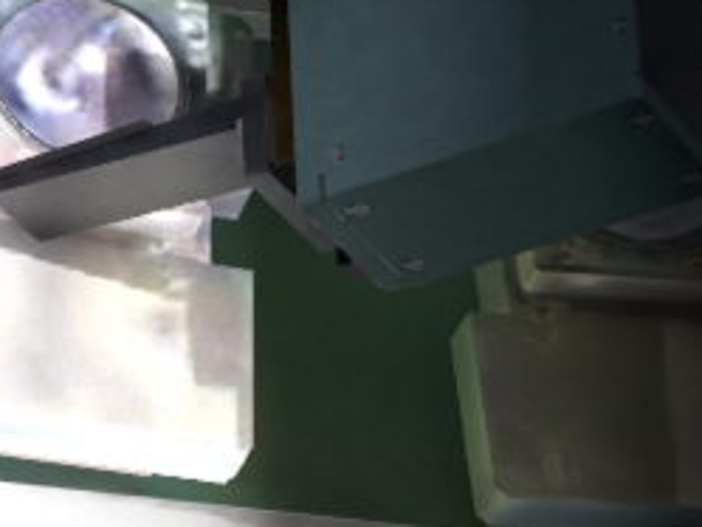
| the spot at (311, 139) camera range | 1124mm |
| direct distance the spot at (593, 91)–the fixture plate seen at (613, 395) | 152mm |
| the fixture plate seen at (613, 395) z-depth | 1228mm |
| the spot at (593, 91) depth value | 1093mm |
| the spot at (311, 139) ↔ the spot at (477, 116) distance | 41mm |
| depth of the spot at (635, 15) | 1099mm |
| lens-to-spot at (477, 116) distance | 1105mm |
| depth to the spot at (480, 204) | 1120mm |
